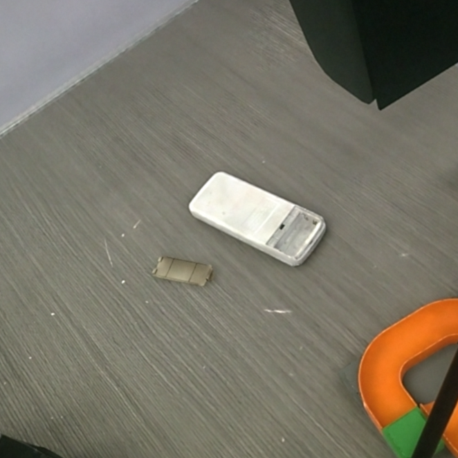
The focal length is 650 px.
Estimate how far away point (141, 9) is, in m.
0.92
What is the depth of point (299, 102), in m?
0.72
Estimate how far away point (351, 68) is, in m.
0.19
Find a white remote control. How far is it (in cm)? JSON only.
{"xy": [273, 225], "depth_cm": 60.9}
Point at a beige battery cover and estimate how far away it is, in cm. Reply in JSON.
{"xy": [191, 272], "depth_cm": 61.7}
